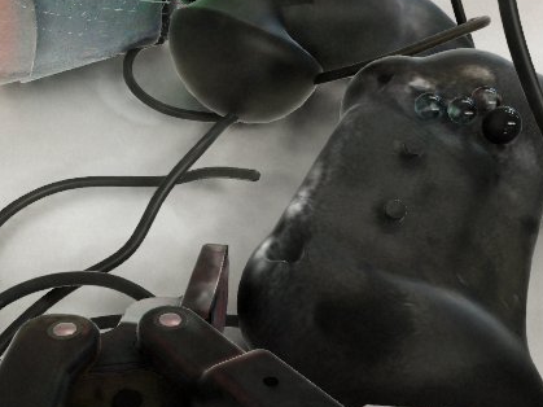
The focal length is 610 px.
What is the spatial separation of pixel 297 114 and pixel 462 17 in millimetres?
77

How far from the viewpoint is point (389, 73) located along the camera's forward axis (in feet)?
0.63

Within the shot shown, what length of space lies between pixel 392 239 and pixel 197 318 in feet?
0.20

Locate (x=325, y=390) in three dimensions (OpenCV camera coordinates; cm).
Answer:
(1.2, 4.1, 13.2)

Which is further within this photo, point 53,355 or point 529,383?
point 529,383

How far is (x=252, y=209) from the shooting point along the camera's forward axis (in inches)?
8.47

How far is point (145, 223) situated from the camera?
177 mm

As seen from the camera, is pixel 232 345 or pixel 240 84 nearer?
pixel 232 345

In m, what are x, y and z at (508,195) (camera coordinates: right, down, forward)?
(0.065, -0.002, 0.171)

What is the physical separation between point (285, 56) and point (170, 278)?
3.24 inches

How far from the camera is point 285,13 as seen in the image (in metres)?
0.21

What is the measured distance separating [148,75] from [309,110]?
0.07 metres

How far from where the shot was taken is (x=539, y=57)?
0.879 feet

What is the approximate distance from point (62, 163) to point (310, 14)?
0.10 metres

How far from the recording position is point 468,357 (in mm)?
128

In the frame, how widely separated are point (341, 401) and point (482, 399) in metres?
0.03

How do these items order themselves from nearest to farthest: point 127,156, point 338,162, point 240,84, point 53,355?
point 53,355 → point 338,162 → point 240,84 → point 127,156

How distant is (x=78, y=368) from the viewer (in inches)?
3.94

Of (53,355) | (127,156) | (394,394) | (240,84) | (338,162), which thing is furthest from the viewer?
(127,156)

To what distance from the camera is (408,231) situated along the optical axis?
0.516ft

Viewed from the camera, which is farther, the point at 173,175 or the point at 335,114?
the point at 335,114

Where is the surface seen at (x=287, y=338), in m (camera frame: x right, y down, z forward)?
(0.004, 0.032, 0.141)

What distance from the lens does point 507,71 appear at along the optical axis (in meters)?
0.19
